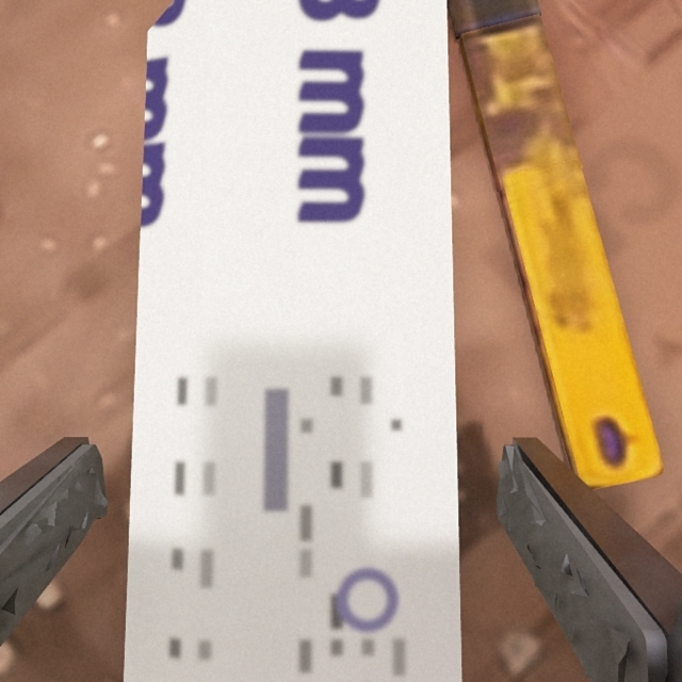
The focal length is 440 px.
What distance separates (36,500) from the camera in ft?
0.209

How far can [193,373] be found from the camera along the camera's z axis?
0.074 m

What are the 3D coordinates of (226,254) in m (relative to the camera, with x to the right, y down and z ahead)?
(-0.020, -0.015, 0.076)

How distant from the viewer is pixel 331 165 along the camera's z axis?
7.7 cm

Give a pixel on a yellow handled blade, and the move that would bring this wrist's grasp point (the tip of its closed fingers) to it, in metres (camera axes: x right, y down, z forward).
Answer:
[597,433], offset (0.069, -0.003, 0.024)

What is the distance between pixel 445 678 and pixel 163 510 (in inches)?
2.09

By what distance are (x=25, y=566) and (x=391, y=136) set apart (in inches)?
3.42

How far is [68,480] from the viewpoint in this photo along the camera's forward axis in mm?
71

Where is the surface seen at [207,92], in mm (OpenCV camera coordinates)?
(-24, -44, 78)

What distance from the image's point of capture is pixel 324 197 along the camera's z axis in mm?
77

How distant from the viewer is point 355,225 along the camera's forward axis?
76mm

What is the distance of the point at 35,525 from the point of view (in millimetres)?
62

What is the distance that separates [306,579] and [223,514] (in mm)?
17

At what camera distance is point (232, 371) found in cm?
7.4
